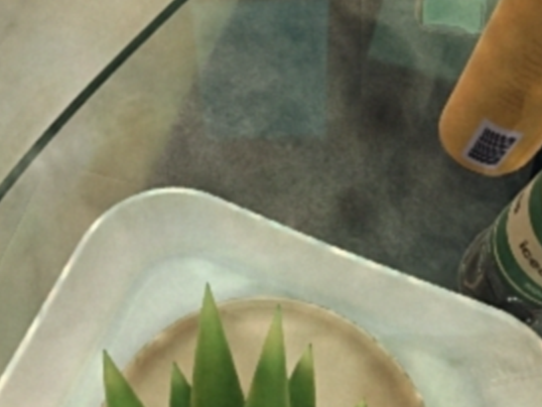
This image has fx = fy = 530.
Calculate the distance from the spot at (493, 247) to the orange chips can near (535, 76).
a: 0.089 meters b: 0.060 meters c: 0.041 meters d: 0.027 meters
a
Which is further off, the spot at (72, 322) or the spot at (257, 386)?
a: the spot at (72, 322) b: the spot at (257, 386)
a
how about the orange chips can near (535, 76), is it farther than 0.12 meters from the camera
a: No b: Yes
b
What depth would a depth sensor at the camera report for the spot at (509, 348)?
a: 0.174 meters b: 0.258 meters
b
quick q: the spot at (151, 229) under 0.2 meters from the cam?
a: Yes b: No
b
